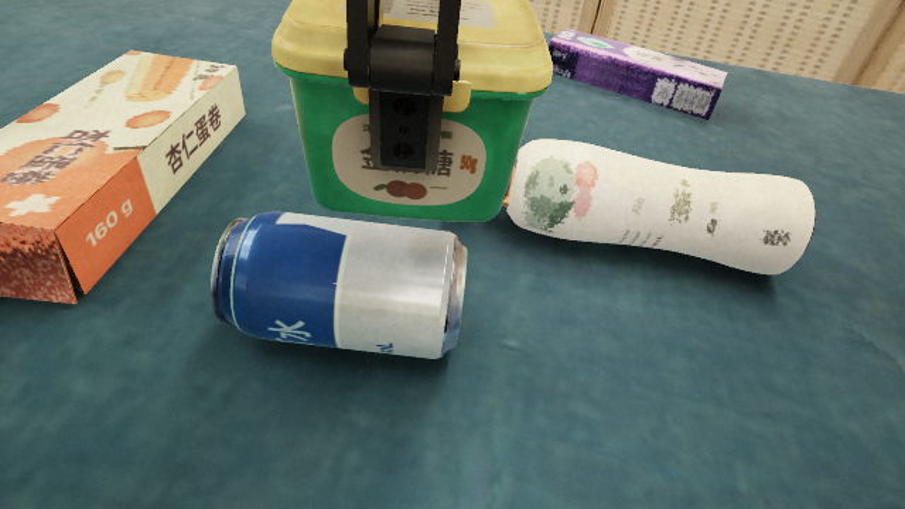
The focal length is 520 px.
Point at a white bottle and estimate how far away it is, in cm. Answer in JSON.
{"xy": [728, 225], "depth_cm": 31.5}
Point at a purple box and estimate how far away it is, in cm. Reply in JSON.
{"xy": [652, 72], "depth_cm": 53.3}
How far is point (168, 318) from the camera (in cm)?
27.5
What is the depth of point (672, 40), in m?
1.056
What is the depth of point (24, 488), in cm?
20.5
